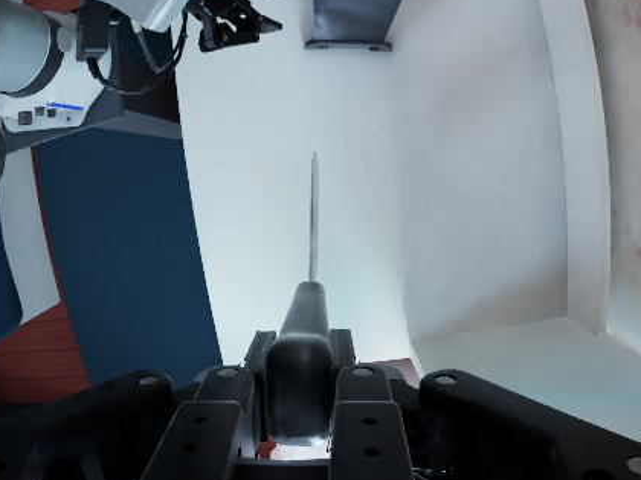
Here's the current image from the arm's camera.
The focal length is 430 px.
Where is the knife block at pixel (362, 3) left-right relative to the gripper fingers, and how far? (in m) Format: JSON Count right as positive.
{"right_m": 0.047}

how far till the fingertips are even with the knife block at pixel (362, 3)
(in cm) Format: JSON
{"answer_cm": 28.7}

